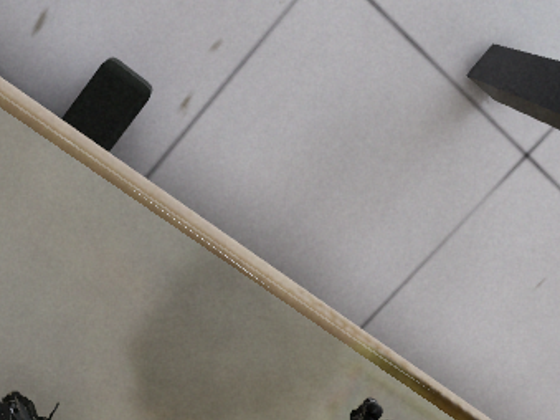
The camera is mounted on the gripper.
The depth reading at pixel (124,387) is 10.9cm.
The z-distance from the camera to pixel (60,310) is 10.5cm.
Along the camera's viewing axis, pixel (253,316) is 10.8cm out.
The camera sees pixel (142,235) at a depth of 10.3cm.
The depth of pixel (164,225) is 10.3cm.
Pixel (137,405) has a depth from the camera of 11.0cm.
